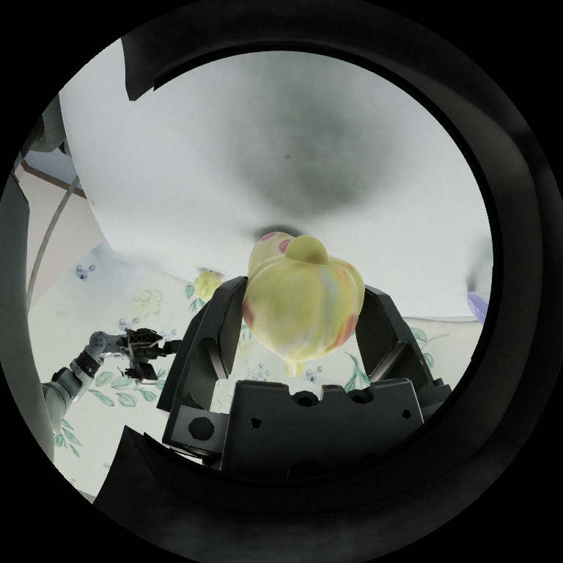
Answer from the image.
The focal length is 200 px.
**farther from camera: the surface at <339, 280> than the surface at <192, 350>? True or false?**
true

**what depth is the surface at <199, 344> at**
about 5.8 cm

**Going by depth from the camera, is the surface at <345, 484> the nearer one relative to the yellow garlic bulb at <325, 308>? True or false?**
true

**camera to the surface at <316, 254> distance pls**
about 8.5 cm

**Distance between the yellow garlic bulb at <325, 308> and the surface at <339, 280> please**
about 1.3 cm

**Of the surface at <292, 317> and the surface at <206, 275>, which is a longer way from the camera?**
the surface at <206, 275>

